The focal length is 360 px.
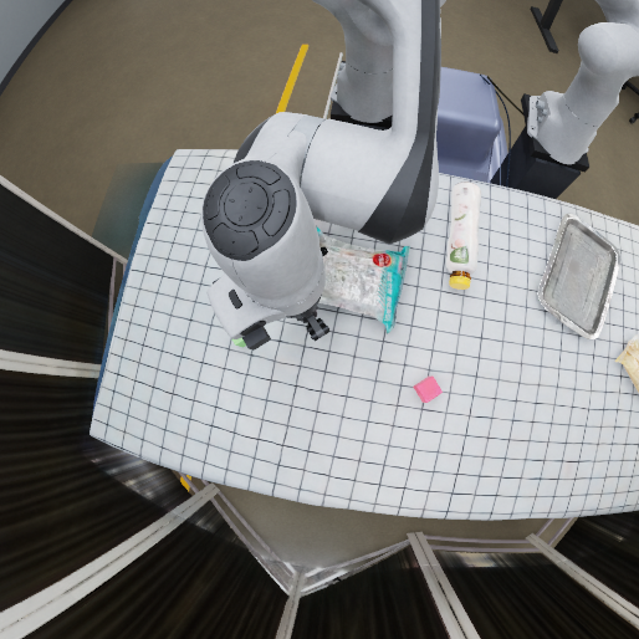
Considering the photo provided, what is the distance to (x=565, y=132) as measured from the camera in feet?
2.00

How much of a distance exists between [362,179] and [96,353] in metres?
1.31

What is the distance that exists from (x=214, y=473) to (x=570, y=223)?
36.62 inches

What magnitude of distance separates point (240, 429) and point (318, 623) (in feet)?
2.59

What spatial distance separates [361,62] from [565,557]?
165.2 cm

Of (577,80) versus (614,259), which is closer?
(577,80)

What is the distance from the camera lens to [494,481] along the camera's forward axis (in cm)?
60.1

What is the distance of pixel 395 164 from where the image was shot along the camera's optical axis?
0.26 metres

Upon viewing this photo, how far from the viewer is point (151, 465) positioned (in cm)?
107.6

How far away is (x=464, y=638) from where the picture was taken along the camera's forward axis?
21.92 inches

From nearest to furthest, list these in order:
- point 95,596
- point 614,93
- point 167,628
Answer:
point 614,93, point 95,596, point 167,628

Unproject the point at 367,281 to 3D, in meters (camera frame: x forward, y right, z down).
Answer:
(0.646, 0.087, -0.068)

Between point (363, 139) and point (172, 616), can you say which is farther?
point (172, 616)

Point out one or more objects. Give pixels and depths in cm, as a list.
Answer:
- white bottle (463,252): 61.9 cm
- steel tray (588,294): 64.2 cm

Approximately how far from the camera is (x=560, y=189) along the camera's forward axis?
789mm

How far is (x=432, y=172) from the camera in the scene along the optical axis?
0.27 m

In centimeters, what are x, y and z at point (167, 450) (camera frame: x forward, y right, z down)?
(65.3, -30.4, 26.9)

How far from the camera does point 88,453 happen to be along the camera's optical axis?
0.84 meters
